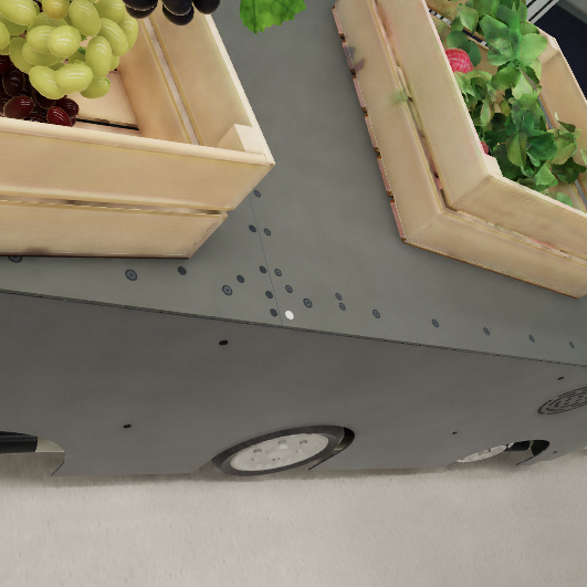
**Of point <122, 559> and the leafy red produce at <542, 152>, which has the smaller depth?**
the leafy red produce at <542, 152>

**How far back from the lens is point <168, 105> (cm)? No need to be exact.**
68 cm

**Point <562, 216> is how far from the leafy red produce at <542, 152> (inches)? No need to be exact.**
4 in

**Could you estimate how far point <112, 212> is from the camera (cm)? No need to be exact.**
56 cm

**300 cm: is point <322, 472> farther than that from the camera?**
no

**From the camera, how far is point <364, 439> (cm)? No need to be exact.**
112 cm

